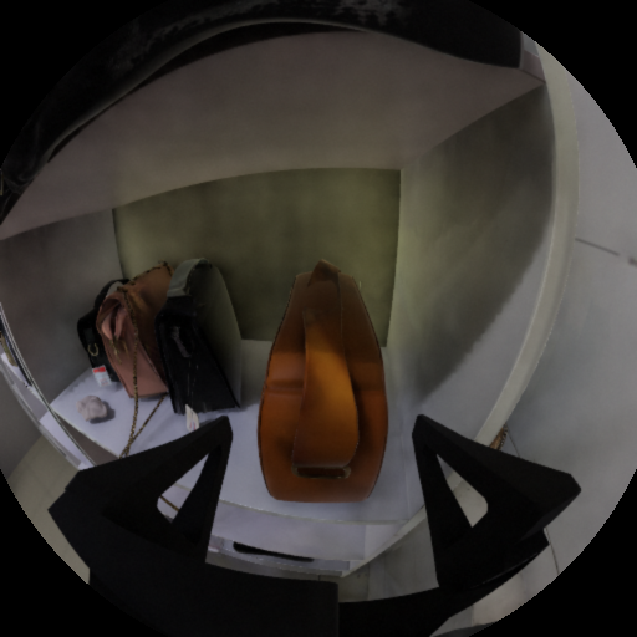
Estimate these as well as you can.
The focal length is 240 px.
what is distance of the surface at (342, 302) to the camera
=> 0.194 m.
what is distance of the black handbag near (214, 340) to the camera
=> 0.269 m.
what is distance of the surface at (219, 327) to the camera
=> 0.301 m.
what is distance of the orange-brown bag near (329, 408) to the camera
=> 0.114 m.
